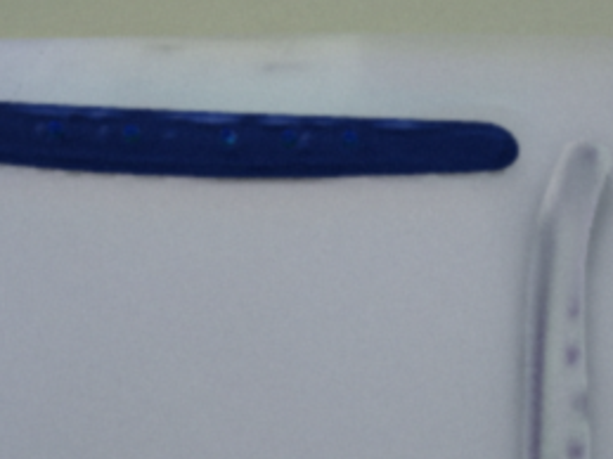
Checking: how far is the white ruler at column 547, row 429 from my camera right now (centimetres)?
=> 20.9 cm
What depth does the camera see the spot at column 256, row 270 at (centimetres)?
=> 26.1 cm
Judge whether the spot at column 332, row 408 lies more than 10 cm away from the camera.
=> yep
Find the depth of the spot at column 571, row 386. Answer in centimetres.
=> 21.7 cm
Would you say the spot at column 405, row 304 or the spot at column 358, row 74 is farther from the camera?
=> the spot at column 358, row 74
